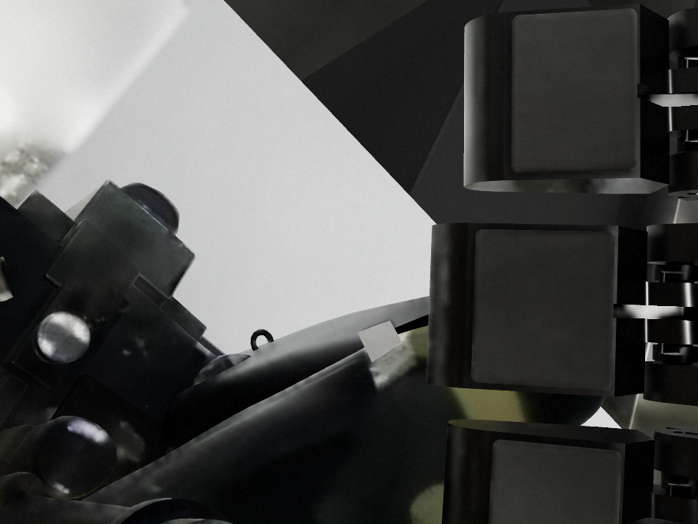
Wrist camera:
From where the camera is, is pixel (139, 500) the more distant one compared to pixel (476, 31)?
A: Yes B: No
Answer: A: Yes
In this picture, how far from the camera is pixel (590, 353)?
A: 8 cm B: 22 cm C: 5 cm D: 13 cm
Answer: D: 13 cm
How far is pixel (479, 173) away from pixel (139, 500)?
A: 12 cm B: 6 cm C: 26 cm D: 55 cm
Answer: A: 12 cm
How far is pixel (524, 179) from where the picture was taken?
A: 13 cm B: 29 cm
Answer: A: 13 cm
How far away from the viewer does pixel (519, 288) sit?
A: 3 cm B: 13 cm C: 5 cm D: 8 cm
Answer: B: 13 cm
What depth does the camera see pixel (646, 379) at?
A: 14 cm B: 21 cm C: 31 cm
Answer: A: 14 cm
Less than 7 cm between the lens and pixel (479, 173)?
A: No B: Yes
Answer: A: No
